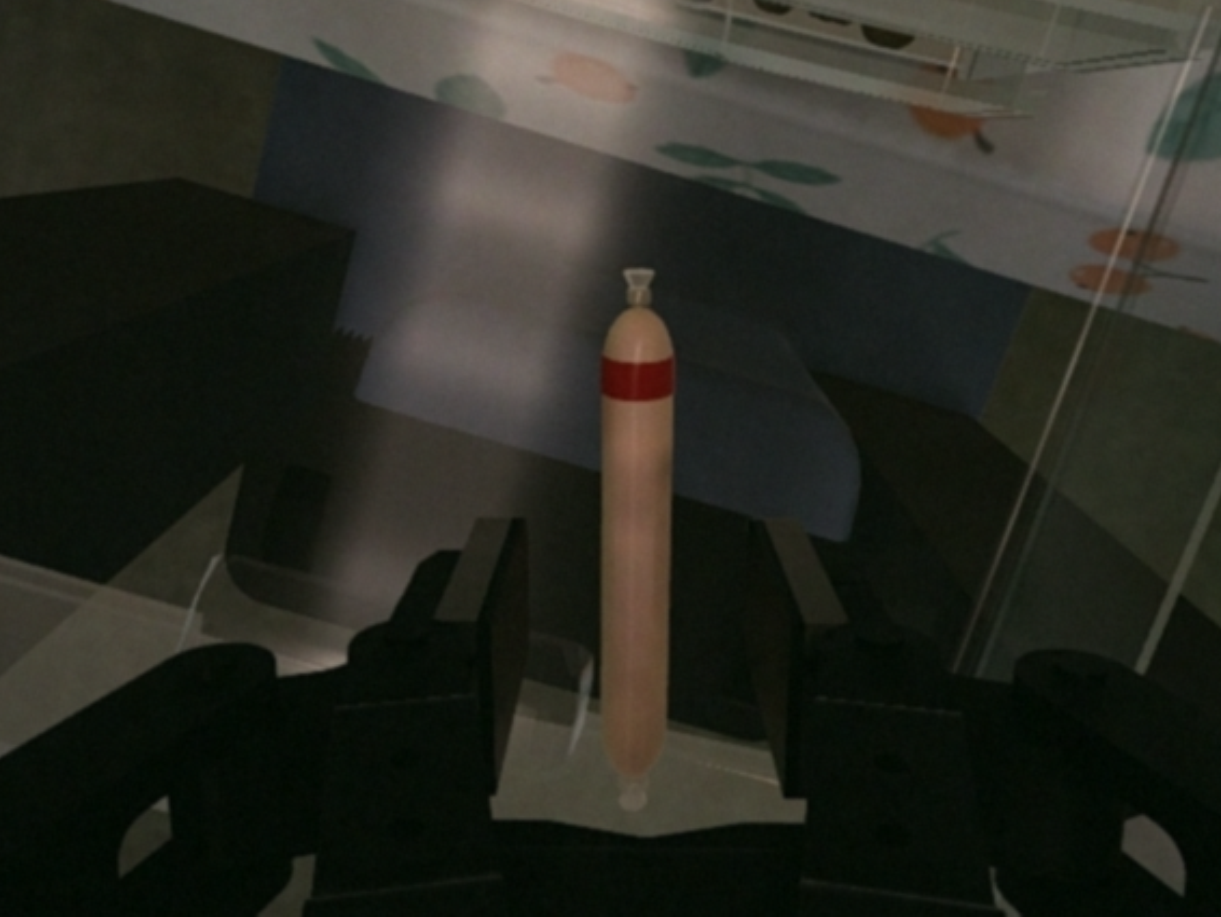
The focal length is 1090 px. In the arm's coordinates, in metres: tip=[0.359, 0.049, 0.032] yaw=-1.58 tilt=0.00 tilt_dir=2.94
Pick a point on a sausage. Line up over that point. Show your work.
Sausage: pixel (639, 689)
Going straight down, the gripper lands at: (636, 555)
Gap right in the image ≈ 0.000 m
Gap up in the image ≈ -0.023 m
Image right, in the arm's axes = (cos(yaw), sin(yaw)) = (cos(-1.58), sin(-1.58)) = (-0.009, -1.000)
Image up, in the arm's axes = (-sin(yaw), cos(yaw)) = (1.000, -0.009)
Move = gap right × image right + gap up × image up = 0.000 × (-0.009, -1.000) + (-0.023) × (1.000, -0.009) = (-0.023, 0.000) m
Target = tip + move = (0.359, 0.049) + (-0.023, 0.000) = (0.336, 0.049) m
Distance to move = √((-0.023)² + 0.000²) = 0.023 m
Lined up before moving (within 0.02 m)? 0.023 ≥ 0.02, so no
